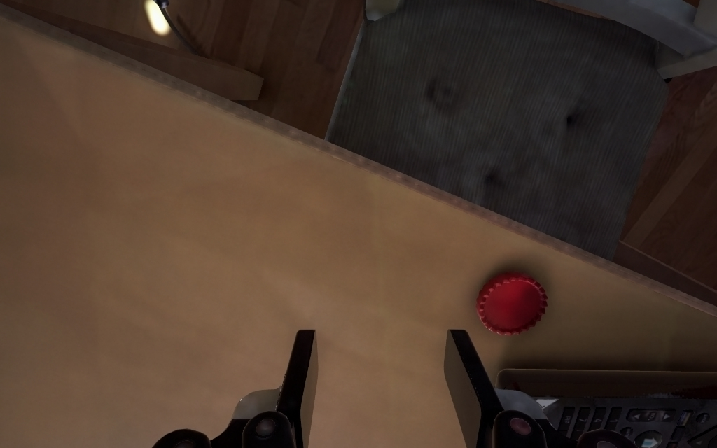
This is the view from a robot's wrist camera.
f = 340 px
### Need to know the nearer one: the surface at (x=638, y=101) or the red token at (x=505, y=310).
The red token at (x=505, y=310)

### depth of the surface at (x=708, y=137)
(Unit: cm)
About 88.2 cm

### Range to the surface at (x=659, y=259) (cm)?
About 99.8 cm

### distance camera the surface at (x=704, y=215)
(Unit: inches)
About 37.6 in

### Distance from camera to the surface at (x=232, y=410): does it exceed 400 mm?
No

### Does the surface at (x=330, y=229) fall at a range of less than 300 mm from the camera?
Yes

